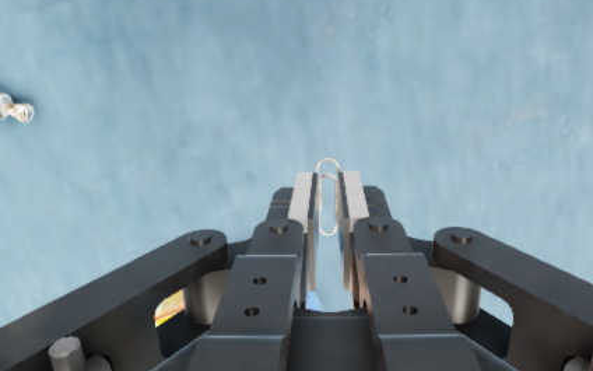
The z-distance from the camera to point column 230, row 259 is 11 centimeters.
In camera coordinates, point column 590, row 130 has a depth of 21 centimeters.
Going straight from point column 560, row 265 to point column 536, row 168 covers 5 centimeters.
Comparing point column 351, row 340 and point column 560, row 265, the smaller distance from the camera belongs to point column 351, row 340.
